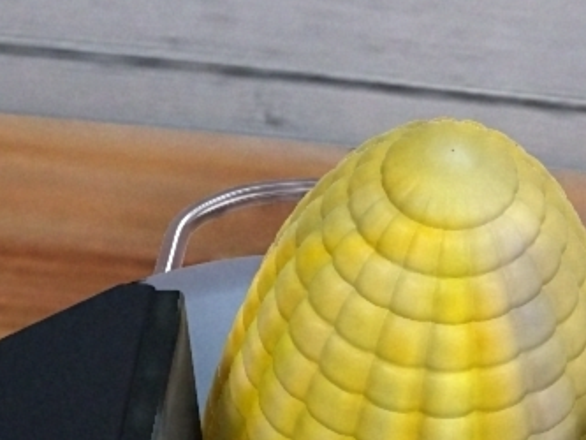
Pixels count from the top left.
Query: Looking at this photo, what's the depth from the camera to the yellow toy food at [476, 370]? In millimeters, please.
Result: 94 millimetres from the camera.
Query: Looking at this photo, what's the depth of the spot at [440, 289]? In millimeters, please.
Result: 91 millimetres from the camera.
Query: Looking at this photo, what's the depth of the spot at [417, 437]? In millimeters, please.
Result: 95 millimetres from the camera.
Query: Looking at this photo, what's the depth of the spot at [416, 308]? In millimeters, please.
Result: 92 millimetres from the camera.
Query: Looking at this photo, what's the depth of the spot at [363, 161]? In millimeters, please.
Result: 95 millimetres from the camera.
